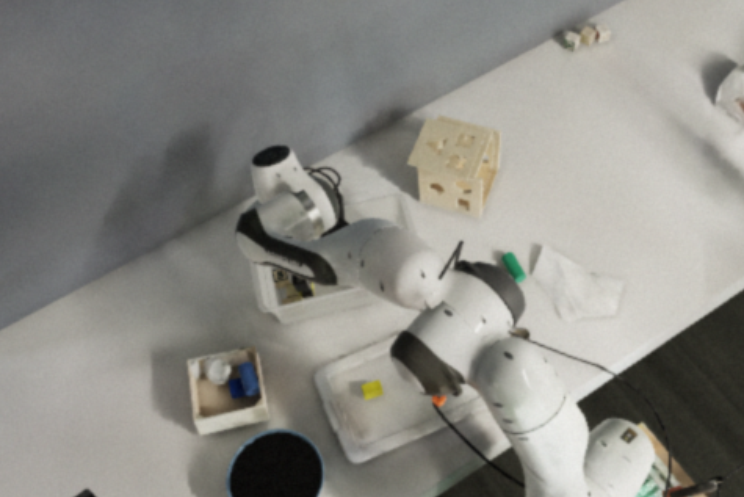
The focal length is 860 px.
Operator: How wide must the gripper open to fit around the wooden toy at pixel (423, 151)?
[A] 0.19 m
[B] 0.43 m
[C] 0.29 m
[D] 0.13 m
Robot: [D] 0.13 m
Operator: What is the Euclidean distance between the blue container at pixel (267, 472) and the wooden toy at pixel (423, 151)?
[A] 0.71 m
[B] 0.34 m
Robot: [A] 0.71 m
Operator: Which sits closer to the camera, the wooden toy at pixel (423, 151) or the blue container at pixel (267, 472), in this frame?
[A] the wooden toy
[B] the blue container
Robot: [B] the blue container
